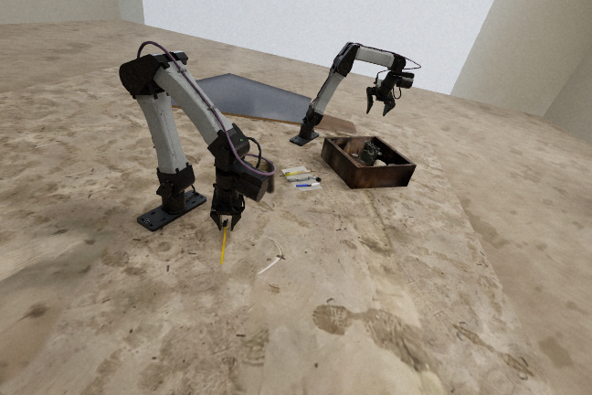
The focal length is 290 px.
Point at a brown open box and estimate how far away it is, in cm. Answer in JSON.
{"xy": [377, 178], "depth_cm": 115.9}
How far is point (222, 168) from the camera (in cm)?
65.9
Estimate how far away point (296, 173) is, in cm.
114.7
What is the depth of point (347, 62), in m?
1.235
